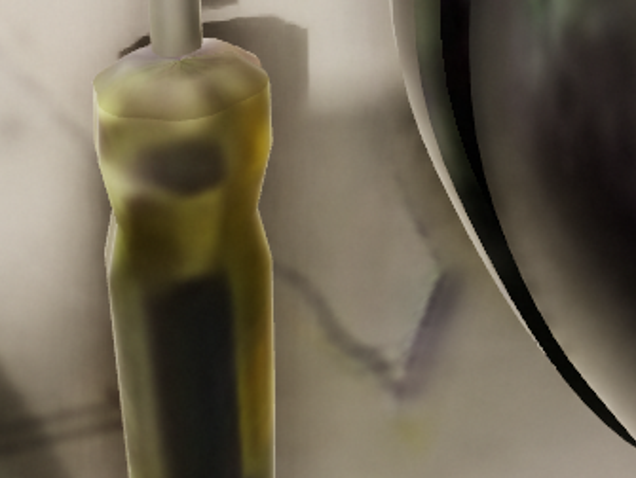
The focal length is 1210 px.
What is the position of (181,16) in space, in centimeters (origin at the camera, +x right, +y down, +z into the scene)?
(-1.4, -2.3, 12.5)

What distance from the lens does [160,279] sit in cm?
13.6

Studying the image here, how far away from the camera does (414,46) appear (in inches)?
4.96

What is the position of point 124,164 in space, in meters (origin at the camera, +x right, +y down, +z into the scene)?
(-0.020, -0.008, 0.128)

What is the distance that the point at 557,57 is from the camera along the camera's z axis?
4.23 inches

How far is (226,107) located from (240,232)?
0.017 m

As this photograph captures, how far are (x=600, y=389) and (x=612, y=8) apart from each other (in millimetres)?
49

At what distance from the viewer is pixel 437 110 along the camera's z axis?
0.129m

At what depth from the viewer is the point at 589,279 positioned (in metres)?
0.114

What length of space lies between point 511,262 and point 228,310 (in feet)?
0.107

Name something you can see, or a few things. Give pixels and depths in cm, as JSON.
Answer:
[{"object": "small yellow handled screwdriver", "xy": [160, 275], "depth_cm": 13.6}]

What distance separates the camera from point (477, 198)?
133mm

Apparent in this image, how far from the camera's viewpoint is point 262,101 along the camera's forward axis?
5.13 inches

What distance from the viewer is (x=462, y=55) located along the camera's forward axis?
125 millimetres

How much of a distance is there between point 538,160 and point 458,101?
0.016 m
